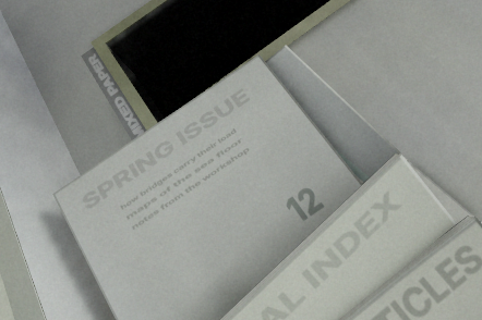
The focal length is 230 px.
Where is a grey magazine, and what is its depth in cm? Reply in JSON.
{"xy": [325, 267], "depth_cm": 12.5}
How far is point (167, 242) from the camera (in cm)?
17.4
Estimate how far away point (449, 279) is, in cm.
12.4
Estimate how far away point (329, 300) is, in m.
0.125
